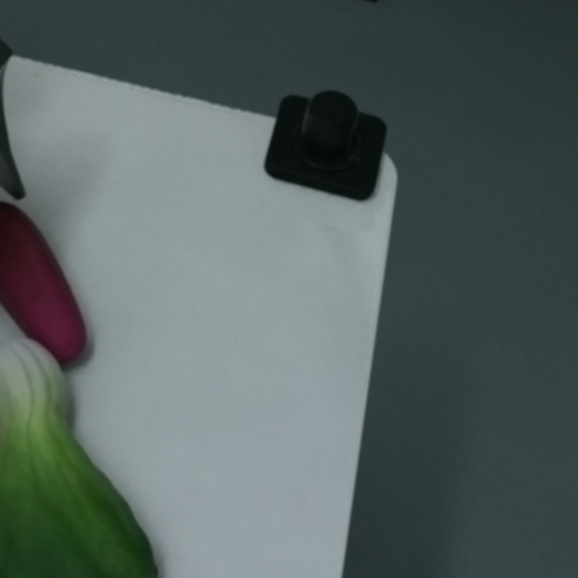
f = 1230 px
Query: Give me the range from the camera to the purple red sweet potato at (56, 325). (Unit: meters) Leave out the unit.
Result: 0.69
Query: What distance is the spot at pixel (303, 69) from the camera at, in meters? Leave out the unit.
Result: 2.00
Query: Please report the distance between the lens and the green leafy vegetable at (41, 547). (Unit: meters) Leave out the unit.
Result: 0.59
